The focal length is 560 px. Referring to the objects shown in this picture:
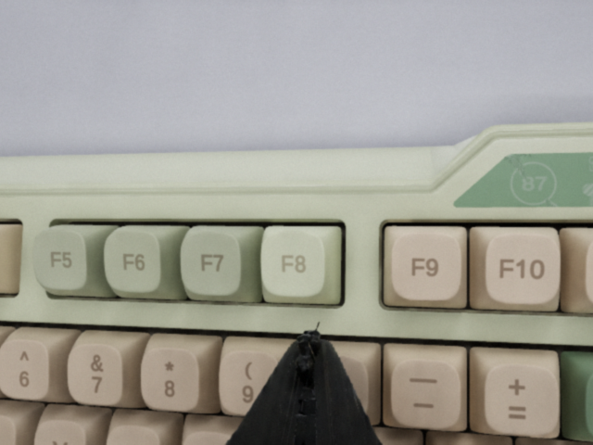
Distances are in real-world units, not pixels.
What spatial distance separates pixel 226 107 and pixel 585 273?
11.2 cm

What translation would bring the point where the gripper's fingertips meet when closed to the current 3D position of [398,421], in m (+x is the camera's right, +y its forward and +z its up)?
(0.019, 0.019, -0.017)

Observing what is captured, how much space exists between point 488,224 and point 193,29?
0.370 ft

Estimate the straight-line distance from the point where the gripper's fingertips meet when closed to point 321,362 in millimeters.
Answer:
16

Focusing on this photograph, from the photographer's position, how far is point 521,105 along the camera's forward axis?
0.16m

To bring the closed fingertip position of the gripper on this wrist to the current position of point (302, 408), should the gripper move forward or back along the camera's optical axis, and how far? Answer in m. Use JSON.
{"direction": "back", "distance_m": 0.029}

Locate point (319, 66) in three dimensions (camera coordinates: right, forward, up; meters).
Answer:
(0.007, 0.171, 0.048)

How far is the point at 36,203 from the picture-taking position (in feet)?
0.49

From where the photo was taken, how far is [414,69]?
0.539 feet

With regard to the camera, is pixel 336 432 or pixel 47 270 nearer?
pixel 336 432

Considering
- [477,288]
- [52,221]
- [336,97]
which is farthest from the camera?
[336,97]

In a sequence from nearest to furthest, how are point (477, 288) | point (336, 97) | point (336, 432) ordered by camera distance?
point (336, 432), point (477, 288), point (336, 97)

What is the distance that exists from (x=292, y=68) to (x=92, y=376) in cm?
10.4

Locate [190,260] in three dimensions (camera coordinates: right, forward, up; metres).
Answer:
(-0.024, 0.127, -0.009)

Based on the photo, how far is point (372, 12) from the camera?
0.17 meters

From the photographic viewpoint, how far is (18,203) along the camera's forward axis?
5.88 inches

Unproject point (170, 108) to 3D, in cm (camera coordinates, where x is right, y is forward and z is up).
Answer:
(-4.0, 17.9, 3.6)

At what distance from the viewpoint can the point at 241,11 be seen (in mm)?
179

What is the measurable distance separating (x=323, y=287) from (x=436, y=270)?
24 millimetres

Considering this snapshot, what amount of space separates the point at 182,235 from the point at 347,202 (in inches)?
1.61

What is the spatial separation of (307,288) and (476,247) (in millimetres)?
37

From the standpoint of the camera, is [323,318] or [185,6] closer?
[323,318]

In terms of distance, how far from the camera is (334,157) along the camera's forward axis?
155 millimetres

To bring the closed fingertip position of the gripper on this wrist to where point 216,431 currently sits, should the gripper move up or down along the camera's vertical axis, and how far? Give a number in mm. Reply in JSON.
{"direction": "down", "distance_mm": 23}

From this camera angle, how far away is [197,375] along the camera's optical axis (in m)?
0.13

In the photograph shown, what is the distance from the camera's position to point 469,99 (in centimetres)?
15.9
